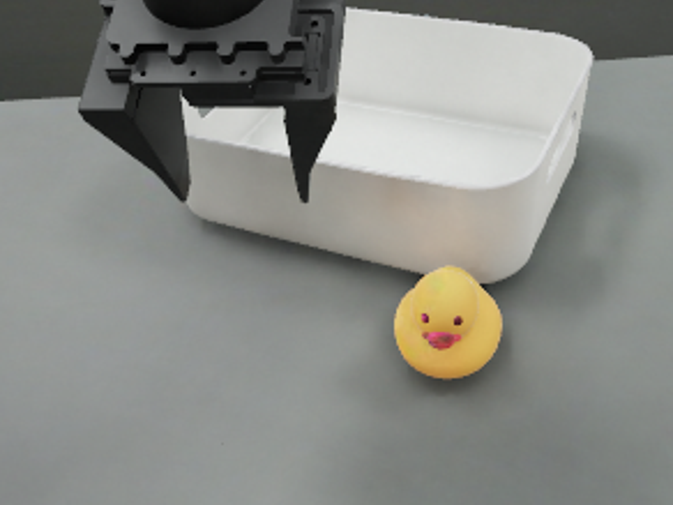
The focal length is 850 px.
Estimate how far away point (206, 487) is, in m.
0.453
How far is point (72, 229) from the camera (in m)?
0.649
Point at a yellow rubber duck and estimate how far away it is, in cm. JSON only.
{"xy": [469, 333], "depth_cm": 48.8}
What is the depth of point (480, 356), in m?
0.488
